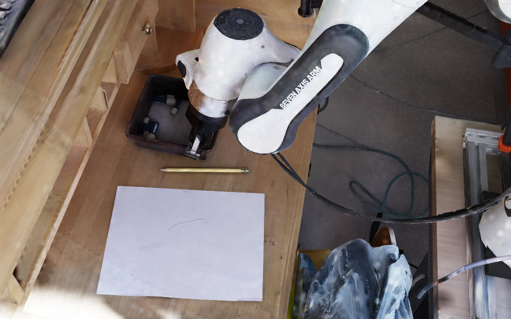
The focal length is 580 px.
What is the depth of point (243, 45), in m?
0.805
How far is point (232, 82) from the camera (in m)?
0.864
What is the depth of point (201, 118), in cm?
95.5
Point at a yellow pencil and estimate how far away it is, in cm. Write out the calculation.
Location: (177, 170)
Endpoints: (159, 169), (249, 170)
Apparent size = √((249 - 159)² + (170 - 169)²) = 90 px
True size ≈ 17.3 cm
Distance from the camera = focal length × true size / apparent size = 580 × 17.3 / 90 = 111.5 cm
